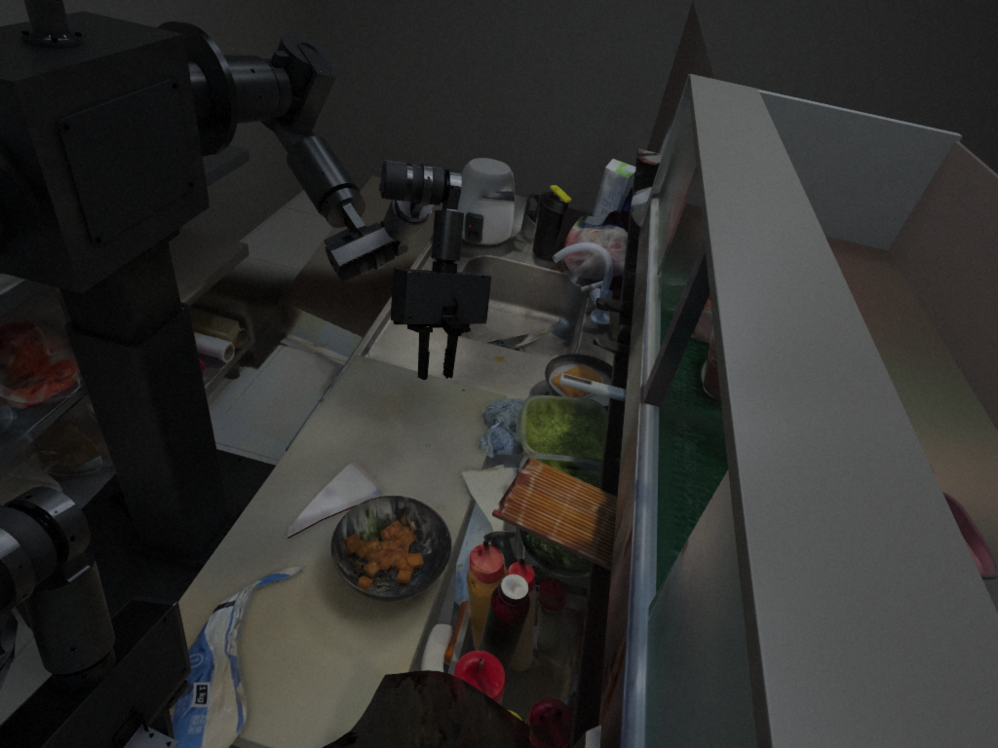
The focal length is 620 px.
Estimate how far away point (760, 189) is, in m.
0.78
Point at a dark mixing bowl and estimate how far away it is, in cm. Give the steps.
Location: (373, 516)
Endpoints: (331, 548), (451, 548)
Apparent size = 451 - 331 = 120 px
Actual size ~ 17.2 cm
Depth = focal length * actual size / apparent size = 620 * 17.2 / 120 = 88.9 cm
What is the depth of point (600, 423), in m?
1.22
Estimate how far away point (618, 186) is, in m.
1.79
